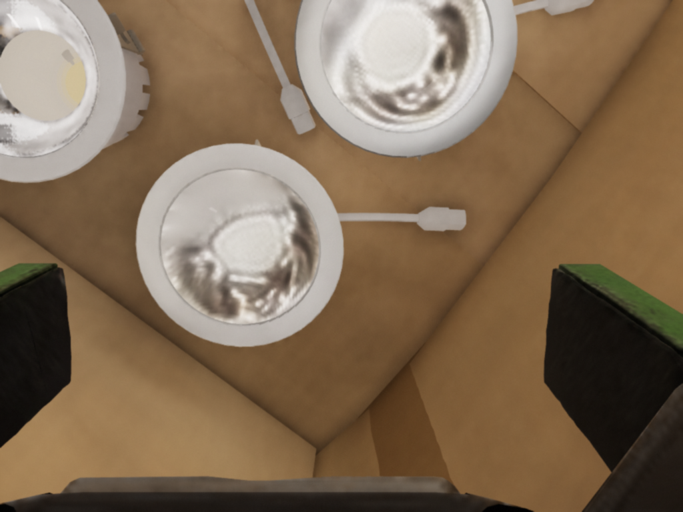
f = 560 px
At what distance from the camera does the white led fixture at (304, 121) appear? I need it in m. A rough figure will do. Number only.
0.21
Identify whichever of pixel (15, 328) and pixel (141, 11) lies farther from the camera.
pixel (141, 11)
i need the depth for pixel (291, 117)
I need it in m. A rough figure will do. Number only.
0.21
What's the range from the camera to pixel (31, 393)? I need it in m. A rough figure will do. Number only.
0.09
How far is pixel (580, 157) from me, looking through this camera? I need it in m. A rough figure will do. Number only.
0.21
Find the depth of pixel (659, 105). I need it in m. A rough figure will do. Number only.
0.19
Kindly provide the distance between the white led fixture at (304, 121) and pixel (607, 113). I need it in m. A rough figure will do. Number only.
0.11
